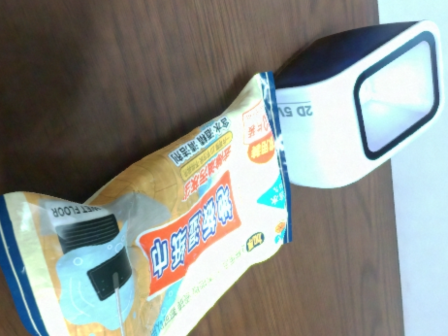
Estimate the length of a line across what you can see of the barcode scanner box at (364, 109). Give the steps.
Actual size ≈ 10.7 cm
Endpoints: (352, 29), (373, 168)
Size in the image = √((373 − 352)² + (168 − 29)²) = 141 px
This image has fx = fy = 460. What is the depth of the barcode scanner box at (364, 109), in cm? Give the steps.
Depth = focal length × actual size / size in the image = 460 × 10.7 / 141 = 34.9 cm
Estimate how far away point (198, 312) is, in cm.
28.1
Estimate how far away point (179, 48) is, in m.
0.284
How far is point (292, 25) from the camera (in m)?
0.365
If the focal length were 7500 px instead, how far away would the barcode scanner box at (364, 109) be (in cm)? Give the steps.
Depth = focal length × actual size / size in the image = 7500 × 10.7 / 141 = 569.1 cm
